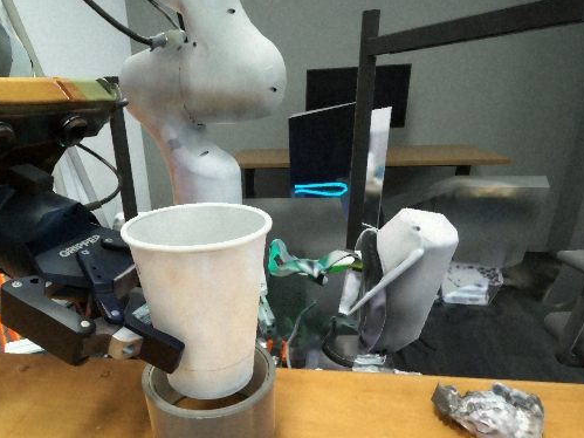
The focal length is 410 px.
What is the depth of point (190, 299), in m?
0.223
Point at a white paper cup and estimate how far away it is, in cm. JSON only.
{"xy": [214, 283], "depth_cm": 21.9}
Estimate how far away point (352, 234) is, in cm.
90.3
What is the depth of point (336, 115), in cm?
179.9
